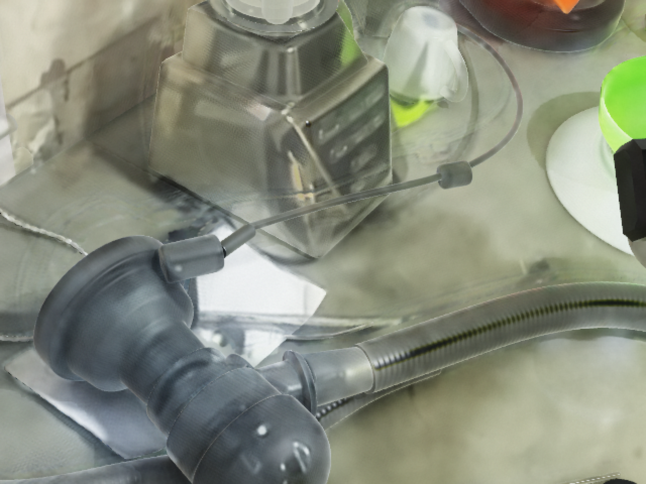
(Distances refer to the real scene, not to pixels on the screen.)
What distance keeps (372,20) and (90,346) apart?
0.534m

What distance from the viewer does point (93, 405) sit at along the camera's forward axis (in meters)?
0.780

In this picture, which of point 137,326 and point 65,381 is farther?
point 65,381

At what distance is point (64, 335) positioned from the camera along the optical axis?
2.420ft

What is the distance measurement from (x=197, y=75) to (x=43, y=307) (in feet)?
0.775

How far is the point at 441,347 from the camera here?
0.797 m

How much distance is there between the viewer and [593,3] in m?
1.141

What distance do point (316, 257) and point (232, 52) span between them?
178 millimetres

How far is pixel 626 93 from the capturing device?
1032 mm

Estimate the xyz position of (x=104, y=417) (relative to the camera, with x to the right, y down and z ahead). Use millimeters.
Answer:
(-150, 121, 774)

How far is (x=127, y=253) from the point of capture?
744 mm

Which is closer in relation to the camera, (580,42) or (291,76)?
(291,76)

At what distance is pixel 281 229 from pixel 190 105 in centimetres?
12.3

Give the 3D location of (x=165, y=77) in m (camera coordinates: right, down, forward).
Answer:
(-0.124, -0.130, 0.887)

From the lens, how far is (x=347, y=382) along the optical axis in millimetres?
764

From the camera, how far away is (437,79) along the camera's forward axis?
1057 millimetres

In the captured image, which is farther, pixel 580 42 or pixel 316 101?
pixel 580 42
